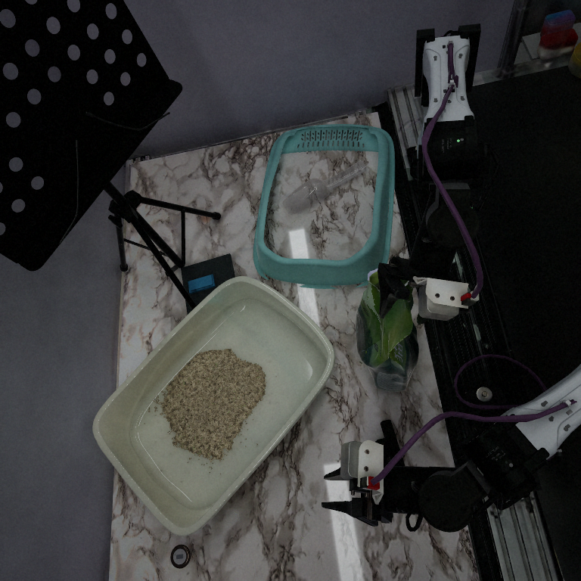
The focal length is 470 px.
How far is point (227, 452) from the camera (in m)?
0.984
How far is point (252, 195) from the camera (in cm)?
122.8
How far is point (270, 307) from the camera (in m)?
1.077
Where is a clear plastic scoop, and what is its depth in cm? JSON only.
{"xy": [315, 194], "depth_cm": 114.9}
